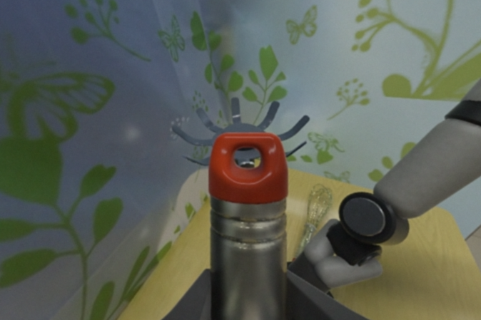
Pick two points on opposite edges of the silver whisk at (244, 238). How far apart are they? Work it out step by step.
Actual span ≈ 2.4 cm
Edge pixels: (209, 238), (286, 238)
Apparent span = 286 - 209 = 77 px
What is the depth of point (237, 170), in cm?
6.2
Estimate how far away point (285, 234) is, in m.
0.060
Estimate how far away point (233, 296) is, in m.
0.054
